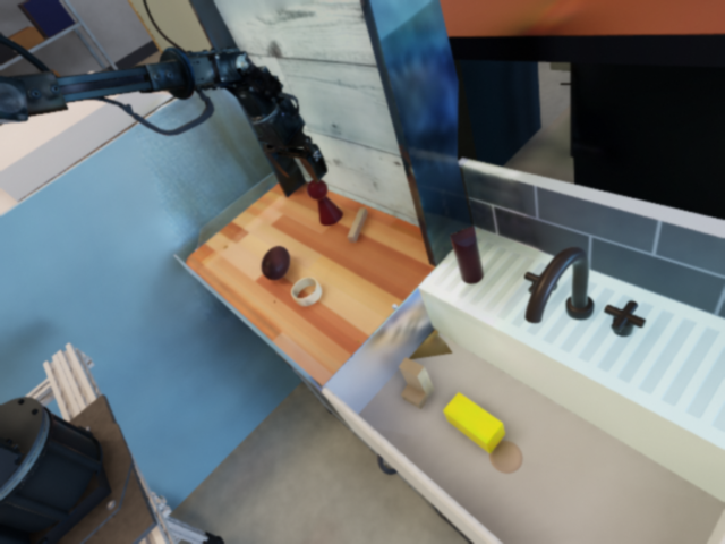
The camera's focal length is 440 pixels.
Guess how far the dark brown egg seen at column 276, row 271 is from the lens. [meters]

0.611 meters

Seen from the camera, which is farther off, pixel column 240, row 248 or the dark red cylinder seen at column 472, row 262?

pixel column 240, row 248

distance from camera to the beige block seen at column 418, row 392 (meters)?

0.537 meters

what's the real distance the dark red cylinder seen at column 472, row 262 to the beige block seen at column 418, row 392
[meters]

0.171 meters

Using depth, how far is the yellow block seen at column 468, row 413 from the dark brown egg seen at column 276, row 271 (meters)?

0.306 meters

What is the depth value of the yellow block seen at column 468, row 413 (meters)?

0.486 meters

